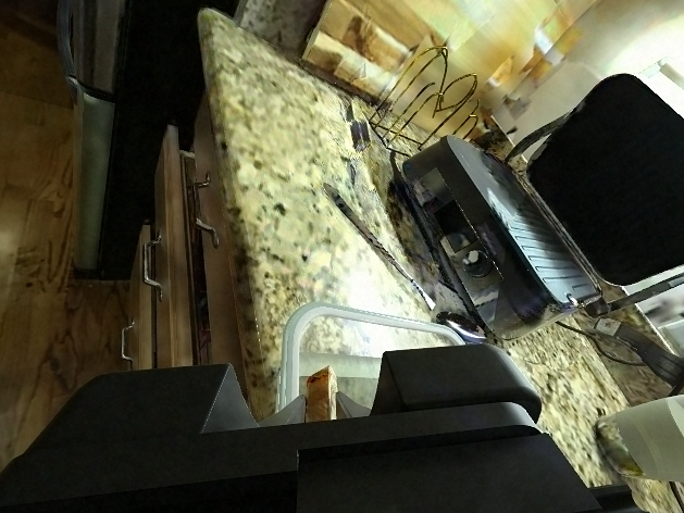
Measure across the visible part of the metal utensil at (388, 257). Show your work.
Physical size ~ 18.7 cm
Edges: (323, 183), (432, 307)
Size in the image = sqrt((432 - 323)**2 + (307 - 183)**2) = 165 px
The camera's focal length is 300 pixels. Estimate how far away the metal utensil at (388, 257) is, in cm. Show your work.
Distance = focal length * physical size / size in the image = 300 * 18.7 / 165 = 34.0 cm
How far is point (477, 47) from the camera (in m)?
0.583
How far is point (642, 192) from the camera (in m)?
0.444
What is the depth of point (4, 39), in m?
1.214
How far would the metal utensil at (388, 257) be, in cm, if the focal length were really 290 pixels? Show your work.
Distance = focal length * physical size / size in the image = 290 * 18.7 / 165 = 32.9 cm
